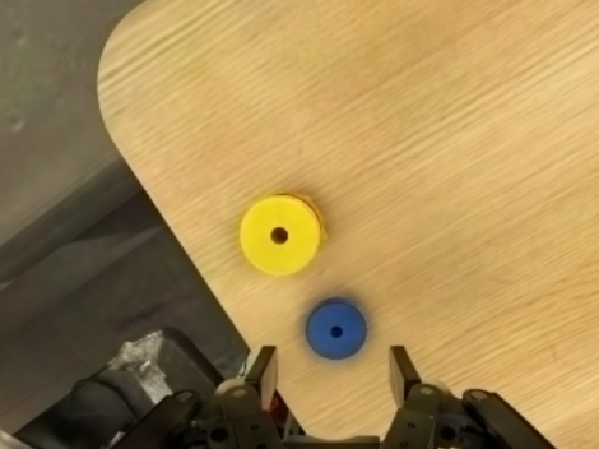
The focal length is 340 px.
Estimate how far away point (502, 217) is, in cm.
20.5
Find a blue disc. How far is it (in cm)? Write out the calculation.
Position in the image: (320, 319)
Edges: (336, 297), (336, 359)
Size in the image = 359 - 297 = 62 px
Actual size ≈ 3.8 cm
Distance from the camera = focal length · actual size / size in the image = 340 · 3.8 / 62 = 20.8 cm
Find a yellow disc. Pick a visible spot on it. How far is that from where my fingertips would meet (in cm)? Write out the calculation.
Where the fingertips would meet: at (333, 358), depth ≈ 18.4 cm
Yellow disc: at (261, 237), depth ≈ 15.2 cm
Forward = object depth - fingertip depth = 15.2 - 18.4 = -3.2 cm
Right of the fingertips ≈ -3.1 cm
Down from the fingertips ≈ -6.3 cm
Total distance = √(forward² + right² + down²) = √((-3.2)² + (-3.1)² + (-6.3)²) = 7.7 cm
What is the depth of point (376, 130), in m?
0.196
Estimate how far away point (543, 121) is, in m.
0.196
